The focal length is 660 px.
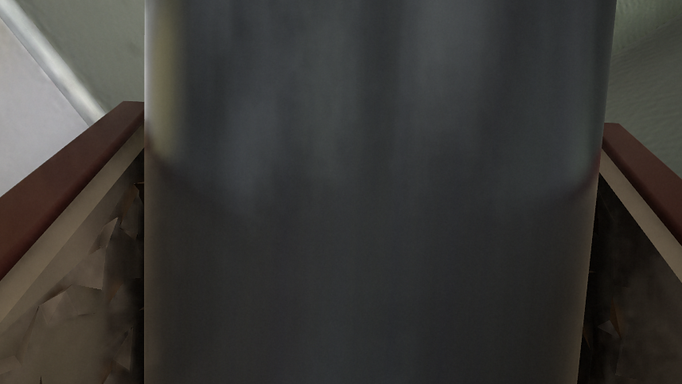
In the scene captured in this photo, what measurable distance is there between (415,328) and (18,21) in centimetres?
11.0

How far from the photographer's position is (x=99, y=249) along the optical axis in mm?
47

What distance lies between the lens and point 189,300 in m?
0.05

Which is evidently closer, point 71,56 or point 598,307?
point 598,307

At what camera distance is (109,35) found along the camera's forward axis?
0.484 ft

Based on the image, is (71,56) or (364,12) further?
(71,56)

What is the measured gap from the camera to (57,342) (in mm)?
43

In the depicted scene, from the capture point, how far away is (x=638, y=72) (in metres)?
0.31

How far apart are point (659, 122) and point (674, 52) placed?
0.07 metres

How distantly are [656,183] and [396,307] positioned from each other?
26 millimetres

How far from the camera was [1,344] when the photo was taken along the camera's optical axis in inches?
1.44

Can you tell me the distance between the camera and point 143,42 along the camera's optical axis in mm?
161

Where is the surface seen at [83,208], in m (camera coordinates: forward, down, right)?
(0.048, 0.001, -0.018)

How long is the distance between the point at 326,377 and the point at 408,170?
0.048 ft

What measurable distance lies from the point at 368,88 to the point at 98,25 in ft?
0.41

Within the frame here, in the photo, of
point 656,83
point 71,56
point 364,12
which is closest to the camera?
point 364,12

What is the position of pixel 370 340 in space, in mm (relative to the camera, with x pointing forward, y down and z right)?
(42, 9, 2)

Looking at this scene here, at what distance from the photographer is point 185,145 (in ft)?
0.15

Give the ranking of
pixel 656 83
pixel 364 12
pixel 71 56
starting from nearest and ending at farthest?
pixel 364 12 < pixel 71 56 < pixel 656 83

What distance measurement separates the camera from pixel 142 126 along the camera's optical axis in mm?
63

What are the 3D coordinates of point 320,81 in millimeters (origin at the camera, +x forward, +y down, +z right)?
(39, -6, -1)

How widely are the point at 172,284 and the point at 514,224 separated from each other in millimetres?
24
